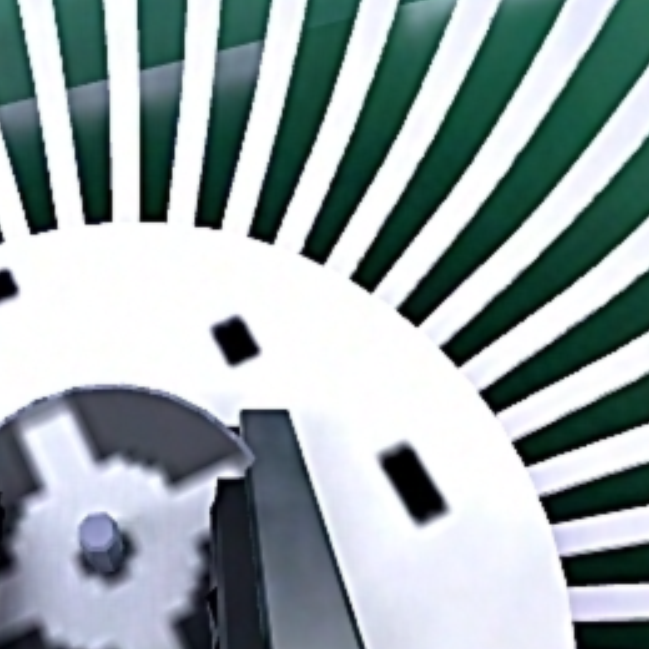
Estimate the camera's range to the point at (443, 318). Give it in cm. 11.8 cm
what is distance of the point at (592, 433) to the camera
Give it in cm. 14.2 cm
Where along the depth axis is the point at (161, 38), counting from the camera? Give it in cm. 16.1 cm
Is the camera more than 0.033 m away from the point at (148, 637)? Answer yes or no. yes
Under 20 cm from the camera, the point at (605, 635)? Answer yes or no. yes
